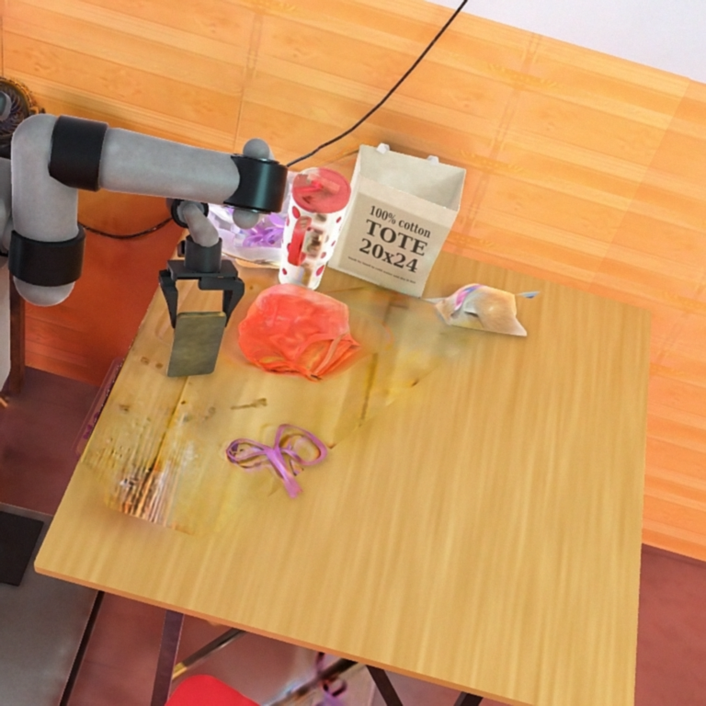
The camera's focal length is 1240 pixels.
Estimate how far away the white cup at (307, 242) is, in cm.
217.6
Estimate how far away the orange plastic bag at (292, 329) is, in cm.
216.4
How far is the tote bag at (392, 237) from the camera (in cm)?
229.4
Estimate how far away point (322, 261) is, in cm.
218.5
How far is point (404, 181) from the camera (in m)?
2.26
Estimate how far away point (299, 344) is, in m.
2.13
